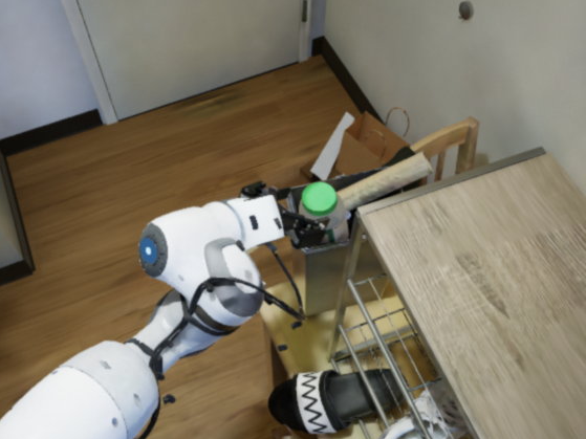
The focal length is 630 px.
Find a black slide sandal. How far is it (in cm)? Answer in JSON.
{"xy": [334, 402], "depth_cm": 133.6}
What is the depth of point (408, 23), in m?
2.13
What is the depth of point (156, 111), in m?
2.80
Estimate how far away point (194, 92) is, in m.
2.82
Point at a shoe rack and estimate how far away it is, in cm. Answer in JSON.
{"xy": [521, 348], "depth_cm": 77.1}
